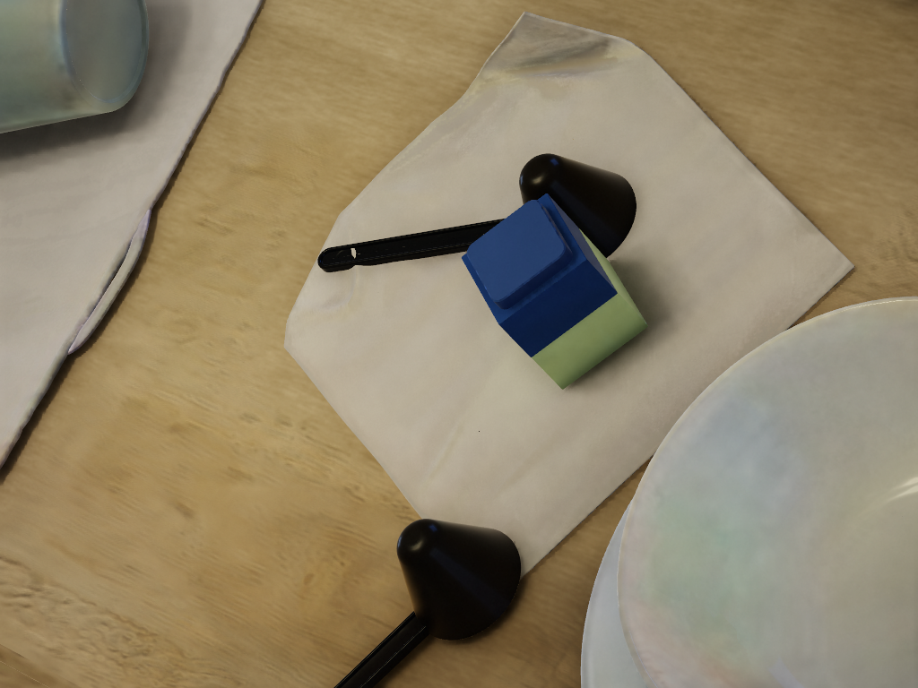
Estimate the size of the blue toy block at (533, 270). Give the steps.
Physical size ~ 3.7 cm
Edge pixels: (499, 223), (574, 325)
Size in the image = sqrt((574 - 499)**2 + (325 - 223)**2) = 127 px
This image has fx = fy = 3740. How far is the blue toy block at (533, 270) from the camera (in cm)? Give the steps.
Distance = focal length * physical size / size in the image = 3740 * 3.7 / 127 = 109.0 cm
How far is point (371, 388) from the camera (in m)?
1.147
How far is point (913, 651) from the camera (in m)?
0.988
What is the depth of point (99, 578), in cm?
116.8
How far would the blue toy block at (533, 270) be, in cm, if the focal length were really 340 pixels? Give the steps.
Distance = focal length * physical size / size in the image = 340 * 3.7 / 127 = 9.9 cm
